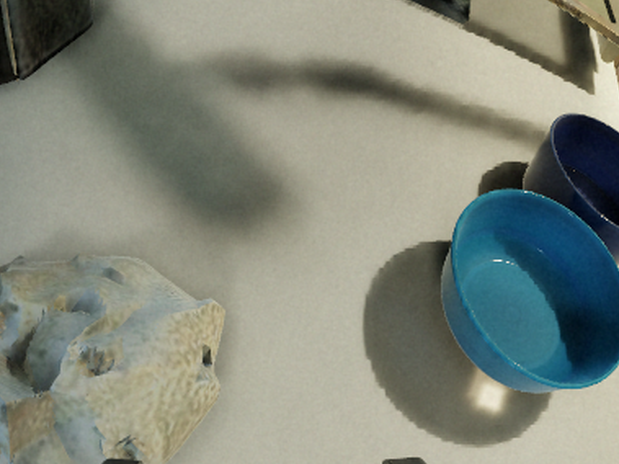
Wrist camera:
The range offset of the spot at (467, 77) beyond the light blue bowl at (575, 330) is 13.6 centimetres.
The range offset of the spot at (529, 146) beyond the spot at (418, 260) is 9.0 centimetres.
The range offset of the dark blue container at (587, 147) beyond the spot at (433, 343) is 9.4 centimetres.
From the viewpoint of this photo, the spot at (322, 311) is 25.8 centimetres away.
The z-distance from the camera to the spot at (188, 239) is 26.2 centimetres.
